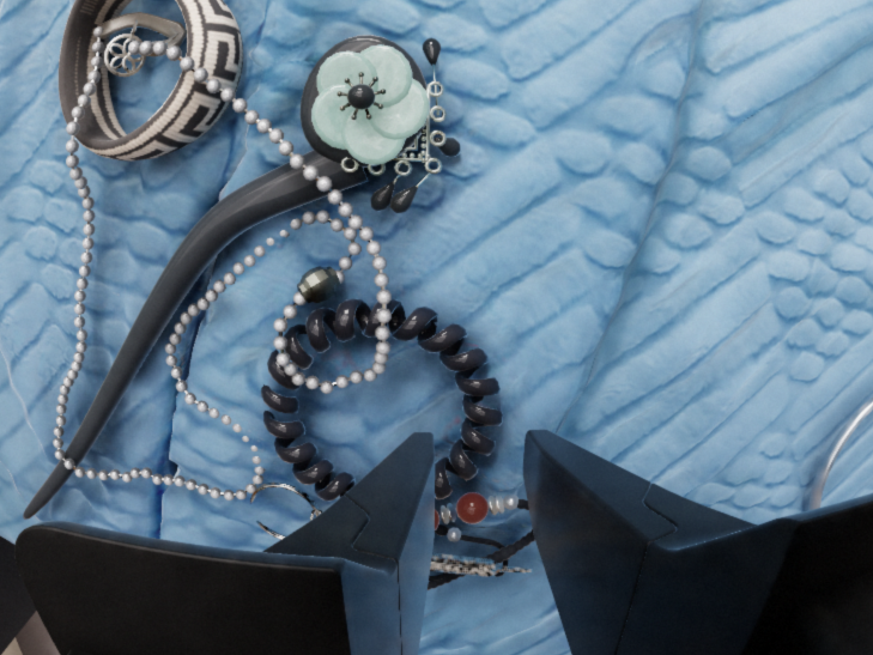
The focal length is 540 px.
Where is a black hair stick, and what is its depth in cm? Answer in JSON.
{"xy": [356, 110], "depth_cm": 9.8}
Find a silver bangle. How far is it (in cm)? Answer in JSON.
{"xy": [849, 430], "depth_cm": 12.6}
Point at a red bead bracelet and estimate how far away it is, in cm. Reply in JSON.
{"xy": [476, 508], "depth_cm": 12.0}
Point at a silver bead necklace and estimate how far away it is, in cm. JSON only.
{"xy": [325, 280], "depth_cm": 11.3}
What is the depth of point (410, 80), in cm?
9.9
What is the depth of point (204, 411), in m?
0.123
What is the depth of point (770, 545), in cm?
3.3
